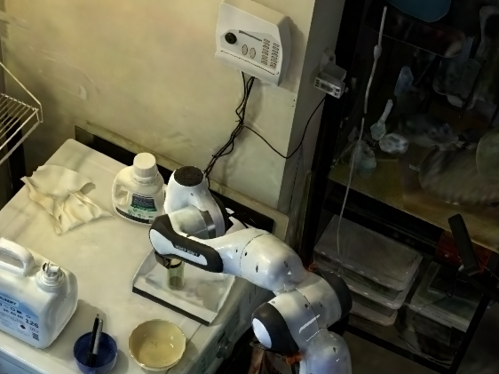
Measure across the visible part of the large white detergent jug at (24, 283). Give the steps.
True size ≈ 22.8 cm
Edge pixels: (1, 331), (40, 253)
Size in pixels = √((40 − 1)² + (331 − 253)²) = 87 px
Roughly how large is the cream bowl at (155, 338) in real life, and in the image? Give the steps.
True size ≈ 13.6 cm
Edge pixels: (137, 325), (175, 363)
Size in pixels = √((175 − 137)² + (363 − 325)²) = 54 px
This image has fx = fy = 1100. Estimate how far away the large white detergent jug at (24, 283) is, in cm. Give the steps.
Distance = focal length × true size / size in pixels = 1100 × 22.8 / 87 = 288.3 cm
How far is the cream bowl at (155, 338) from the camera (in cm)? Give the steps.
Distance = focal length × true size / size in pixels = 1100 × 13.6 / 54 = 277.0 cm
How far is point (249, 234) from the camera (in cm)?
231.7
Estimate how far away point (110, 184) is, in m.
3.080
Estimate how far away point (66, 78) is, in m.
3.161
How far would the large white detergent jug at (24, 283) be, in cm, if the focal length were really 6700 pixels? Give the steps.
Distance = focal length × true size / size in pixels = 6700 × 22.8 / 87 = 1755.9 cm
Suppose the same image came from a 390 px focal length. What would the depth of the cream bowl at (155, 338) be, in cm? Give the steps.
Distance = focal length × true size / size in pixels = 390 × 13.6 / 54 = 98.2 cm
